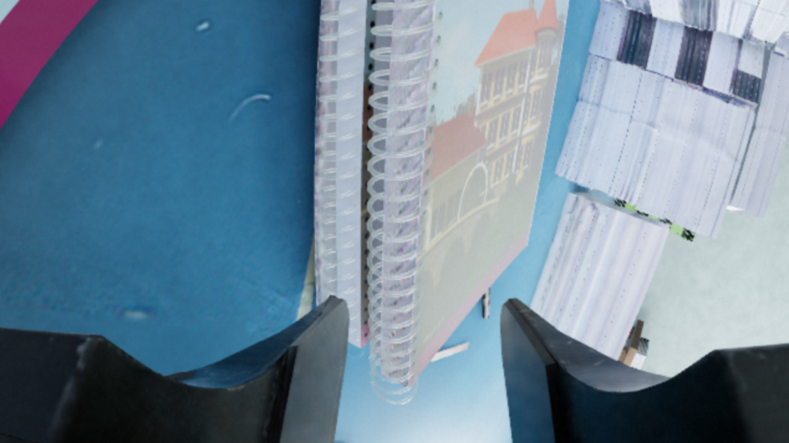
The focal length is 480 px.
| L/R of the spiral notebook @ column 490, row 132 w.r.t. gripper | Right. |
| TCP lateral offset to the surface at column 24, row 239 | Left by 147 millimetres. |
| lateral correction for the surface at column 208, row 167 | Left. |
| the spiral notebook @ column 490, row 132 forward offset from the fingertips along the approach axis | 153 millimetres. |
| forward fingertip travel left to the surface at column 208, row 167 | 77 millimetres. |
